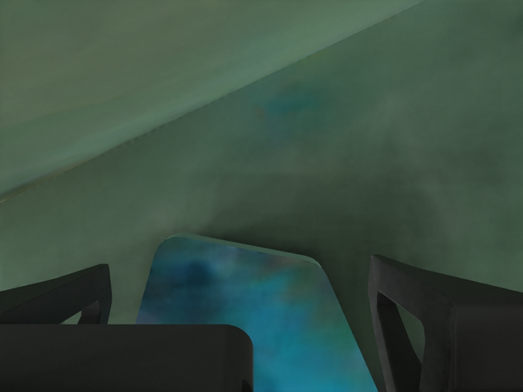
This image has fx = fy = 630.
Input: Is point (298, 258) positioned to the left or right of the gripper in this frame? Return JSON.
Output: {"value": "right"}
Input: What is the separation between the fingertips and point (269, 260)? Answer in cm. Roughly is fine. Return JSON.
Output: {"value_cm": 1}
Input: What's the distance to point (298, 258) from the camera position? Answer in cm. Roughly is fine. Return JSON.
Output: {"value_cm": 21}
